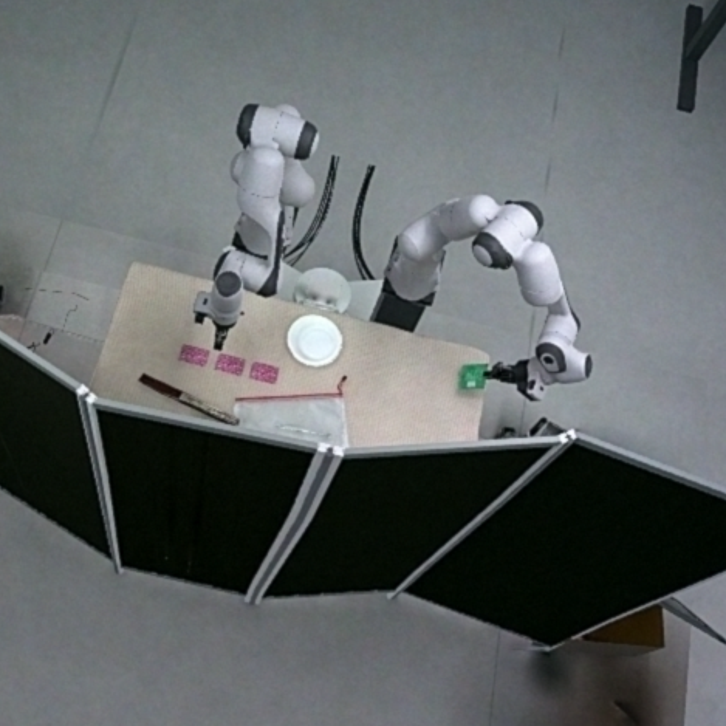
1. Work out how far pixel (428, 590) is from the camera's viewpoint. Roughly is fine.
Approx. 362 cm
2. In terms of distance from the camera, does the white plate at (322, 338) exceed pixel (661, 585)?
Yes
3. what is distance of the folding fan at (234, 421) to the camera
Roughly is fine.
Approx. 315 cm
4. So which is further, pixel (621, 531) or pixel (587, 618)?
Pixel (587, 618)
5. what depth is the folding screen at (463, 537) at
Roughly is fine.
Approx. 298 cm
